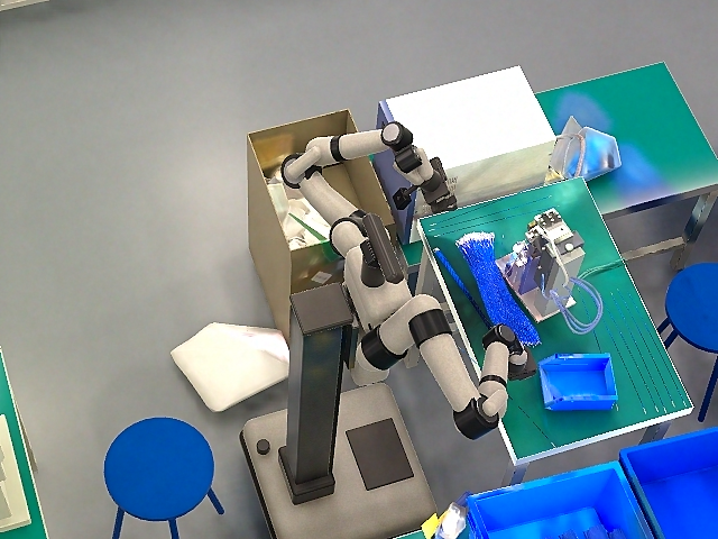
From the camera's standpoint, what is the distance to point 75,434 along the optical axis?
15.223 ft

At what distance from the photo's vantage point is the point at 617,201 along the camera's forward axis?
14.871 ft

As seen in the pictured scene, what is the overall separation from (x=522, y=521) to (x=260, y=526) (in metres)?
0.92

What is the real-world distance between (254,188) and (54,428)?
3.193 feet

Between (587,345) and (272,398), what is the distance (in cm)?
119.5

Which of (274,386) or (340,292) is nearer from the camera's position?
(340,292)

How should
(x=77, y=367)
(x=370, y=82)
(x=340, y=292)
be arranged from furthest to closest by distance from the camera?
(x=370, y=82), (x=77, y=367), (x=340, y=292)

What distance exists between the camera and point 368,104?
5.34 meters

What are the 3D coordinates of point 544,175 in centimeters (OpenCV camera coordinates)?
(53.9, -27.2, 433.7)

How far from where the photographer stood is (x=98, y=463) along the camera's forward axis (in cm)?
459.5

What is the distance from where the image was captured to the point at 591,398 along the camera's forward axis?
379.0 centimetres

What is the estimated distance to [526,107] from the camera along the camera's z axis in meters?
4.24

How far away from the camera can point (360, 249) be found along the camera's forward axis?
3.51m

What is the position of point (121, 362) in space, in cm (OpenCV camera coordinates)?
(-75.8, 29.6, 477.4)

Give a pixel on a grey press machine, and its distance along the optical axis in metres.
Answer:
(546, 267), 3.794 metres

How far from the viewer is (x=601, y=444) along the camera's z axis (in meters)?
4.72

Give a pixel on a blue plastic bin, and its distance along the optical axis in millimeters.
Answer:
[596, 389], 3891 millimeters

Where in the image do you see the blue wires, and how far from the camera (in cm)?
(468, 259), 406.6 cm

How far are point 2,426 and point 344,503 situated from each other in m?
1.11

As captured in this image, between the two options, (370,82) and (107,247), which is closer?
(107,247)
